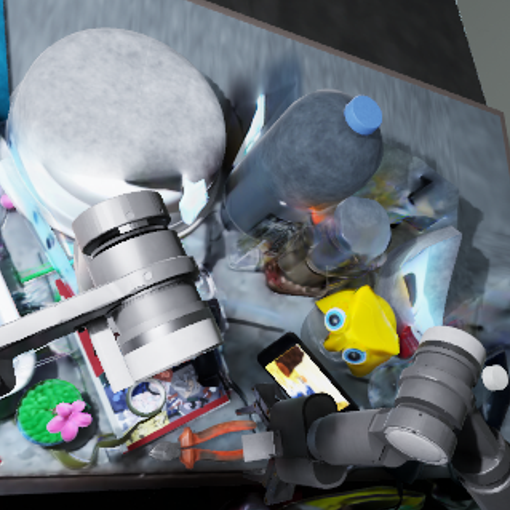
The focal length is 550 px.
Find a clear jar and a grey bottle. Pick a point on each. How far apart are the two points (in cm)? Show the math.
Clear jar: pixel (330, 255), depth ≈ 74.5 cm
Grey bottle: pixel (310, 130), depth ≈ 69.9 cm
Offset across the image ≈ 16.1 cm
Depth offset = 74.5 − 69.9 = 4.6 cm
Distance = √(offset across the image² + depth offset²) = √(16.1² + 4.6²) = 16.7 cm
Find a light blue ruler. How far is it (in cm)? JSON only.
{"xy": [18, 192], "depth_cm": 73.5}
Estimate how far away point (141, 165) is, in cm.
72.3
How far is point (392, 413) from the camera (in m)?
0.44
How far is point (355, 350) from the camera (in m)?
0.75
